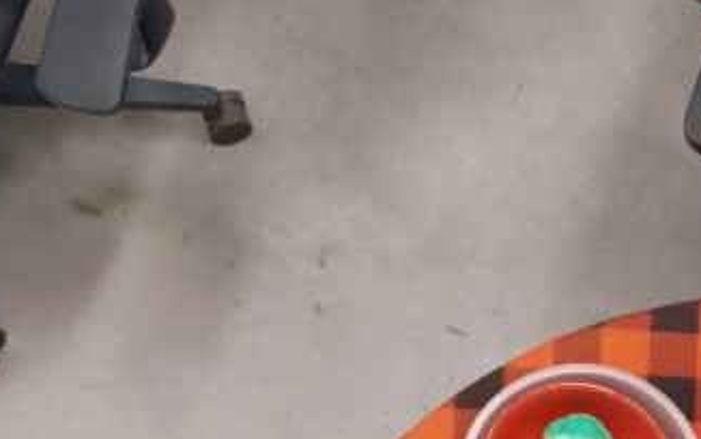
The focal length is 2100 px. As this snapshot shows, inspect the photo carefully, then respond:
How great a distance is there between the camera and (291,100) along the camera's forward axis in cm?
278.3

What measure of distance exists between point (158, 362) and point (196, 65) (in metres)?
0.425

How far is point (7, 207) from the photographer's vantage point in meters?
2.744

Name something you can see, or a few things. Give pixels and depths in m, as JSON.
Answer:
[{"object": "green broccoli", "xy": [579, 437], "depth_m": 1.720}]

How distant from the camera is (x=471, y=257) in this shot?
2669mm

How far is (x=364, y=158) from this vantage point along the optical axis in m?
2.739

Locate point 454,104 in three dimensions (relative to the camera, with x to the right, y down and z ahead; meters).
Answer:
(0.136, -0.150, 2.763)

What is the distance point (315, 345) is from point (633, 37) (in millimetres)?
596

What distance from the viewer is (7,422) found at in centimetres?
261.7

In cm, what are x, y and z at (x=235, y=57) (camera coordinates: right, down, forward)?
(-15.4, -21.6, 281.6)

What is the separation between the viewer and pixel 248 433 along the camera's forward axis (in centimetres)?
258.9

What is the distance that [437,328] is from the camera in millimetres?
2631

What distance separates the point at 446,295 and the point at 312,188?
231mm

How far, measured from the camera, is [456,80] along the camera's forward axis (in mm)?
2778
